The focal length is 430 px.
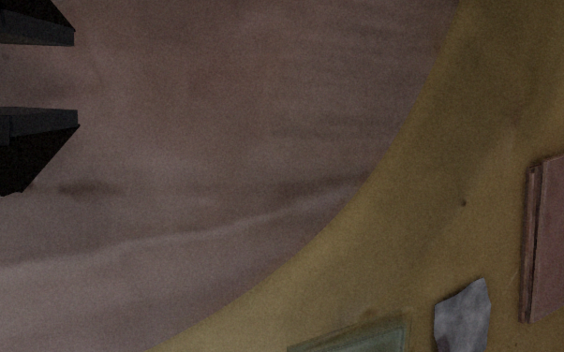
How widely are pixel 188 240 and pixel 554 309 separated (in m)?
0.425

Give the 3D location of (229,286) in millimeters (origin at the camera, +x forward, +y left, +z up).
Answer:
(282, 35, -73)

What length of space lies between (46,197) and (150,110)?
0.069 m

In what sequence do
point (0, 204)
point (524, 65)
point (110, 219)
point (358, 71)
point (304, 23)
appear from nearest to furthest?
point (0, 204), point (110, 219), point (304, 23), point (358, 71), point (524, 65)

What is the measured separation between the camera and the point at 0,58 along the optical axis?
0.645 feet

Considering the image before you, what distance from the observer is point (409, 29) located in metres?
0.313

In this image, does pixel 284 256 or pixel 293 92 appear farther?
pixel 284 256

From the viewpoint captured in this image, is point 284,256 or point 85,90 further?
point 284,256

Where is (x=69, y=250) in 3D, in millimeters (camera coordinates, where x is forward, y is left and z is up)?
(229, 114, -40)

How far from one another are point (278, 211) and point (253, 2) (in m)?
0.132

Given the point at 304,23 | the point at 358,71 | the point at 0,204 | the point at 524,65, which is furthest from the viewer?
the point at 524,65

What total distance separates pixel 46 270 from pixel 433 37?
11.86 inches

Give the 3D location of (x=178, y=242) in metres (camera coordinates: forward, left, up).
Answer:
(0.258, 0.062, -0.040)

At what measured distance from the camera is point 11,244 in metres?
0.215

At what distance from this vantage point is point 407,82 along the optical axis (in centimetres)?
32.2

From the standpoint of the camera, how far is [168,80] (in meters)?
0.236

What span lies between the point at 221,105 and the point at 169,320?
13.6cm

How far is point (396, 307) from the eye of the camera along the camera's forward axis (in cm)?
37.5

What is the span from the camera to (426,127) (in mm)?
349

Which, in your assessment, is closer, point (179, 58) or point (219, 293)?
point (179, 58)

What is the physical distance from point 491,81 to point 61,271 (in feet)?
1.179

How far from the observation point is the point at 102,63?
0.218 meters

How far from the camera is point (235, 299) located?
11.28 inches
